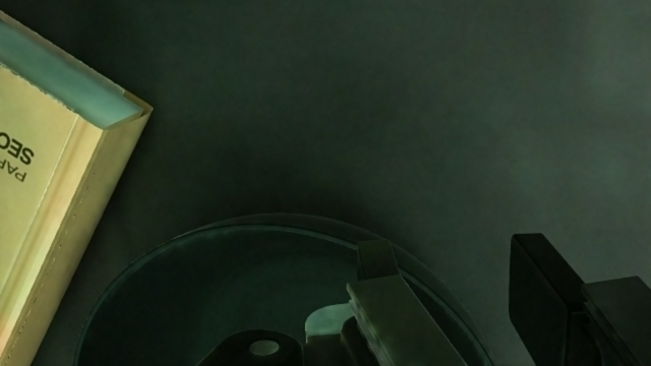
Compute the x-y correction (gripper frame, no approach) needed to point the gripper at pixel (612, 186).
8.6 cm to the right, 1.6 cm down

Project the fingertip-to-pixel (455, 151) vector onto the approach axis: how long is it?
13.0 cm

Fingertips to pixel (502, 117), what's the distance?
13.4 cm

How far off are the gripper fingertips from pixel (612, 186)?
14.4 cm

